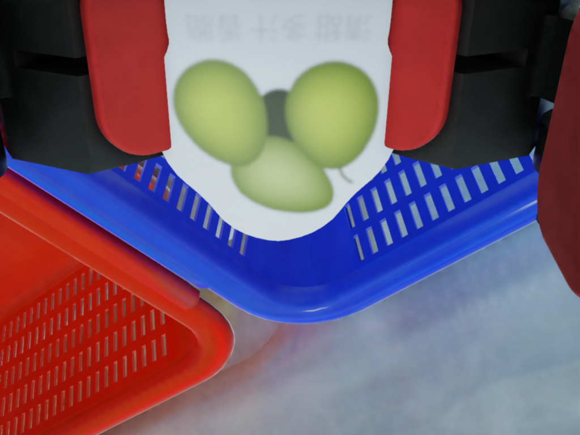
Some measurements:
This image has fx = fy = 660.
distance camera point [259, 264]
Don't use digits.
Two hundred eighty-seven millimetres
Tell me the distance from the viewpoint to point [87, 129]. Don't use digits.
One hundred ten millimetres
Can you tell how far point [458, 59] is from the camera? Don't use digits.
One hundred sixteen millimetres
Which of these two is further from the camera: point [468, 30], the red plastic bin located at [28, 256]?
The red plastic bin located at [28, 256]
